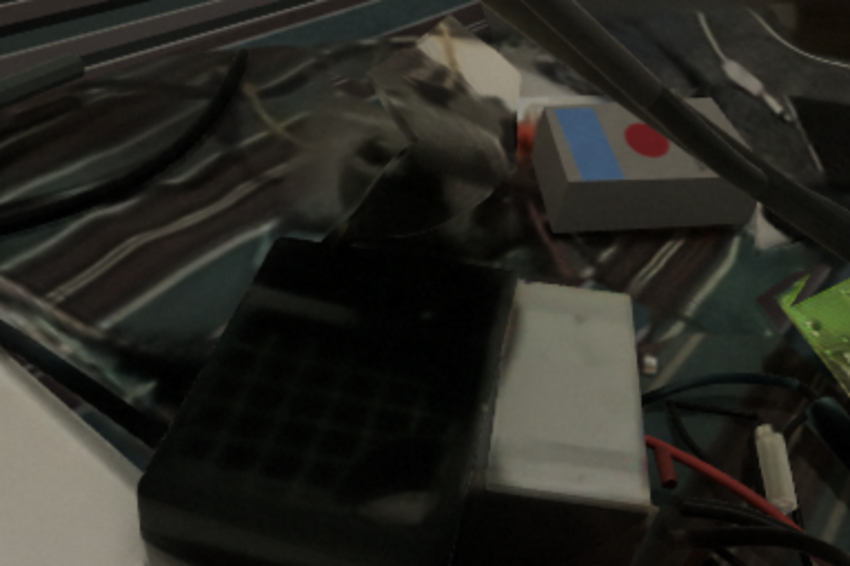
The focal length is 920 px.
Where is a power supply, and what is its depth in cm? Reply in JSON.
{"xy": [507, 367], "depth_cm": 27.8}
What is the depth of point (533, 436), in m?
0.259
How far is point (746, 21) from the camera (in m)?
0.615
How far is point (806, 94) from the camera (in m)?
0.537
